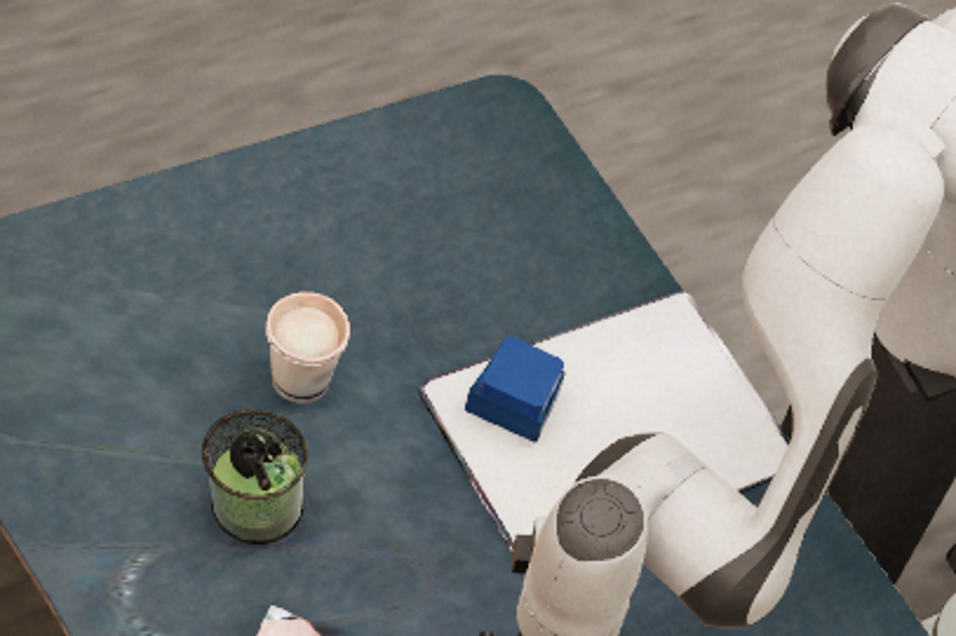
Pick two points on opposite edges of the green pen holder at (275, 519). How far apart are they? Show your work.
Real span: about 12.6 cm
Edge pixels: (254, 408), (254, 544)
Span in pixels = 544 - 408 = 136 px
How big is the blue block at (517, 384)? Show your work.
Real span: about 8.4 cm
Edge pixels: (498, 426), (535, 346)
Span in pixels = sqrt((535 - 498)^2 + (426 - 346)^2) = 88 px
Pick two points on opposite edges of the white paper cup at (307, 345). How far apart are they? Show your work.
Real span: about 10.7 cm
Edge pixels: (307, 293), (307, 403)
Span in pixels = 403 - 293 = 110 px
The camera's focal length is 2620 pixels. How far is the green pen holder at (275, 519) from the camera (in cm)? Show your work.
Distance from the camera = focal length * real span / span in pixels = 2620 * 12.6 / 136 = 242.7 cm
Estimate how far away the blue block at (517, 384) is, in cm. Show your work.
Distance from the camera = focal length * real span / span in pixels = 2620 * 8.4 / 88 = 250.1 cm
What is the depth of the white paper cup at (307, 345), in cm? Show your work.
Distance from the camera = focal length * real span / span in pixels = 2620 * 10.7 / 110 = 254.9 cm
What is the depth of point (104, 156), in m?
3.47
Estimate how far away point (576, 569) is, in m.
2.05
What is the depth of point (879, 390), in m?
2.67
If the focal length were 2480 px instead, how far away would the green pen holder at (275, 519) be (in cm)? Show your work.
Distance from the camera = focal length * real span / span in pixels = 2480 * 12.6 / 136 = 229.8 cm
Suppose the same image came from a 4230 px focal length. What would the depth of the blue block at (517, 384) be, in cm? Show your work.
Distance from the camera = focal length * real span / span in pixels = 4230 * 8.4 / 88 = 403.8 cm
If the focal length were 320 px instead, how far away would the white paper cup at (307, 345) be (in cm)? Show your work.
Distance from the camera = focal length * real span / span in pixels = 320 * 10.7 / 110 = 31.1 cm
